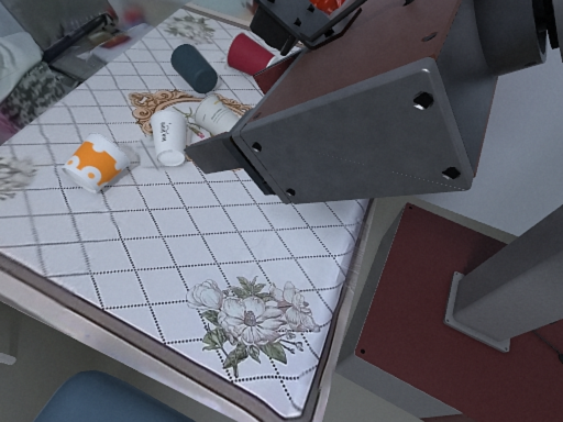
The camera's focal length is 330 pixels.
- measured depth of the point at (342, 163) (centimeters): 12
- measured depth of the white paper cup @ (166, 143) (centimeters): 60
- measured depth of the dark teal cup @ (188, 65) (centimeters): 73
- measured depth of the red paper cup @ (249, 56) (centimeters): 77
